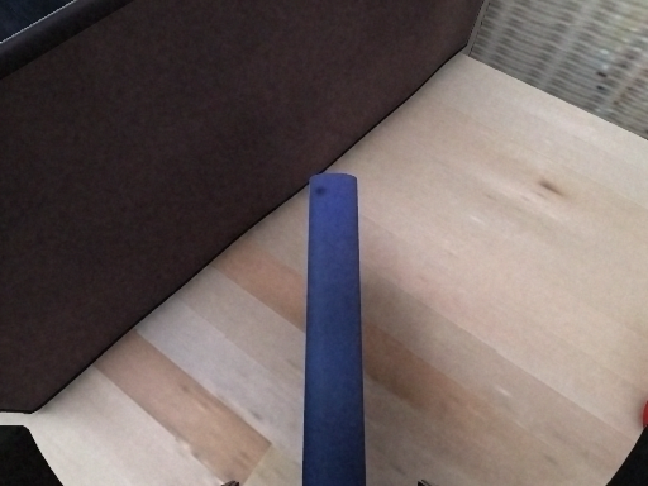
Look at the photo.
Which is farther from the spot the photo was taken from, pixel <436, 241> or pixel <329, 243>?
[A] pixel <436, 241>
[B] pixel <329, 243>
A
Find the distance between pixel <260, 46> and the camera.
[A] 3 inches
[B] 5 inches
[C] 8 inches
C
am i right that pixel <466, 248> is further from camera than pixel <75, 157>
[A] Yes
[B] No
A
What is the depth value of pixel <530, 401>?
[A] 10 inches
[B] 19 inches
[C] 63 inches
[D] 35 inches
A
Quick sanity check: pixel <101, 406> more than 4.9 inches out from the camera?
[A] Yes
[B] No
A
